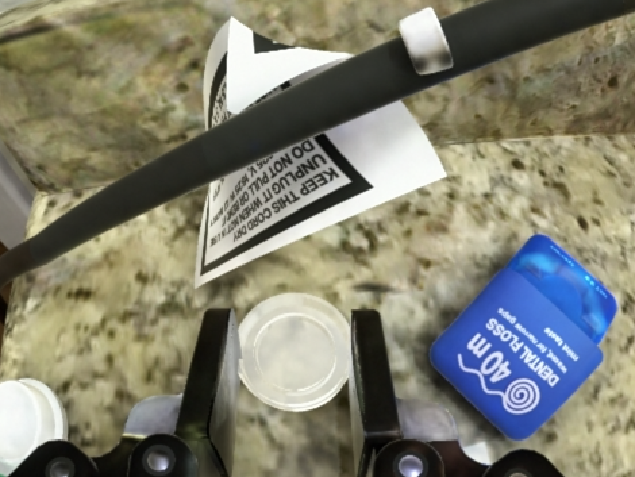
How far does the blue floss container near [520, 341] lie from the point of view of this shot, in meters? No need to be exact. ~0.10 m.
How much farther off is the point at [377, 226] than the point at [241, 184], in meters? No need to be exact. ~0.04 m.
Please report the distance between the lens and the point at [22, 247]. Use meters. No need to be exact. ~0.09 m.
